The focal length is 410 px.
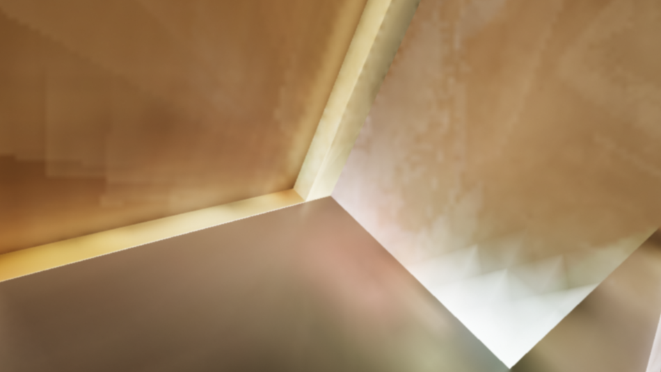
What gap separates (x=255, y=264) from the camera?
0.277 m

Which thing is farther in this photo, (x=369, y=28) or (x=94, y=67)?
(x=369, y=28)

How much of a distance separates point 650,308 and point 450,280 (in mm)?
285

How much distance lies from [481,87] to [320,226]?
0.162 metres

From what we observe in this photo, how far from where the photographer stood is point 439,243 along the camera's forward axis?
12.12 inches

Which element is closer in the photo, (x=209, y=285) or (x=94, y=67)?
(x=94, y=67)

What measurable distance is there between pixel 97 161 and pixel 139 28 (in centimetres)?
7.6

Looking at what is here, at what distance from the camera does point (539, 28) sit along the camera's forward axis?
9.38 inches

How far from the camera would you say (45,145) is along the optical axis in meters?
0.197

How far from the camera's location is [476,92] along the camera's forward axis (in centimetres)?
27.0

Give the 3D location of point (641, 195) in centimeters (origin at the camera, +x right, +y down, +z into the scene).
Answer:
(16.8, 0.5, 21.8)

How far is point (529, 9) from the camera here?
0.240 metres

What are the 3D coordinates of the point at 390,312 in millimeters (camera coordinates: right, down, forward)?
(43, 90, 287)

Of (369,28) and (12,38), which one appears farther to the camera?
(369,28)

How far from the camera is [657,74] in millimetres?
205

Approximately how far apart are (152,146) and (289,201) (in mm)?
135

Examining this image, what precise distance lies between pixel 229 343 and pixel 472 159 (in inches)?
7.64

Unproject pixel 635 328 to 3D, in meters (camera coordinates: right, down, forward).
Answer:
(0.292, 0.137, 0.388)

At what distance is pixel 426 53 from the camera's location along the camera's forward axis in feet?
0.951

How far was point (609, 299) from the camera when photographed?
1.358 feet

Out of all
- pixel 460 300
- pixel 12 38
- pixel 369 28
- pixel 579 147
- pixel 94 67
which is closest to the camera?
pixel 12 38

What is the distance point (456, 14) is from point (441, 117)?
0.069 m

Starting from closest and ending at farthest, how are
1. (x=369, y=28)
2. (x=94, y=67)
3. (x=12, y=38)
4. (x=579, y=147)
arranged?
(x=12, y=38) < (x=94, y=67) < (x=579, y=147) < (x=369, y=28)
